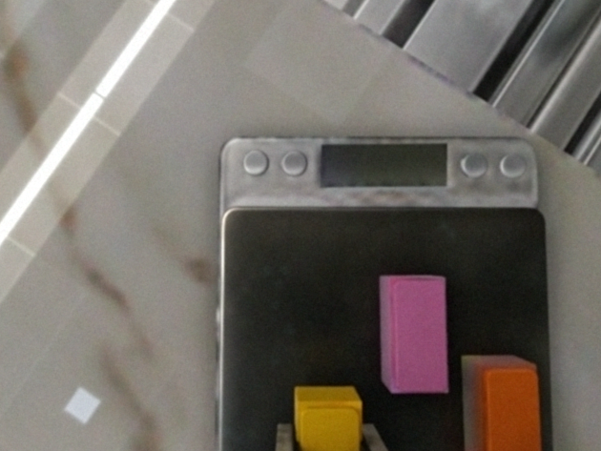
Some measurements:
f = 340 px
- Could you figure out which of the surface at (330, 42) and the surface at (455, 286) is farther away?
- the surface at (330, 42)
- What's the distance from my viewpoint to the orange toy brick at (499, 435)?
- 89 mm
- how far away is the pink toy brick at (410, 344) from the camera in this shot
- 91 mm
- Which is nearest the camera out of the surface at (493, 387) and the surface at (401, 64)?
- the surface at (493, 387)
